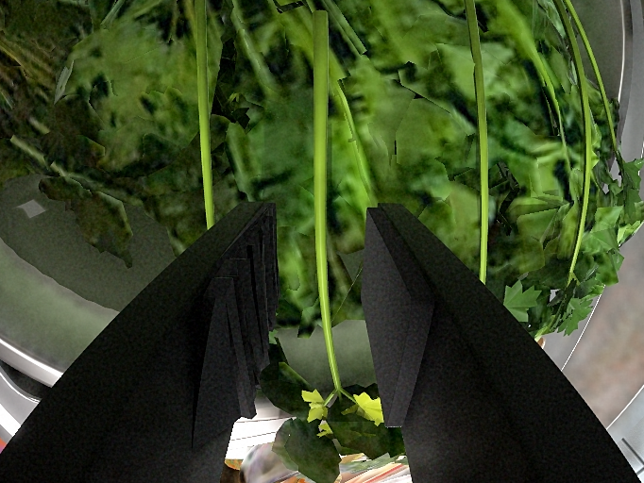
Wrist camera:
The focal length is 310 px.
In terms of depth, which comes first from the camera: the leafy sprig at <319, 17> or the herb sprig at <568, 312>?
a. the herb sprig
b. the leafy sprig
b
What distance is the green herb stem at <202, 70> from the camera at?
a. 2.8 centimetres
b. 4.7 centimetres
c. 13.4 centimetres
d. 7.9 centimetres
d
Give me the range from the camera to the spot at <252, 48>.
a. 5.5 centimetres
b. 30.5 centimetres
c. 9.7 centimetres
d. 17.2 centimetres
c
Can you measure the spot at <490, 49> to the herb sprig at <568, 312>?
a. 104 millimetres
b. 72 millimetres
a
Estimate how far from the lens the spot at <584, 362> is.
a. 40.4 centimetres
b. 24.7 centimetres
b
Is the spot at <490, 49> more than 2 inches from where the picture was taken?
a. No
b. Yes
b
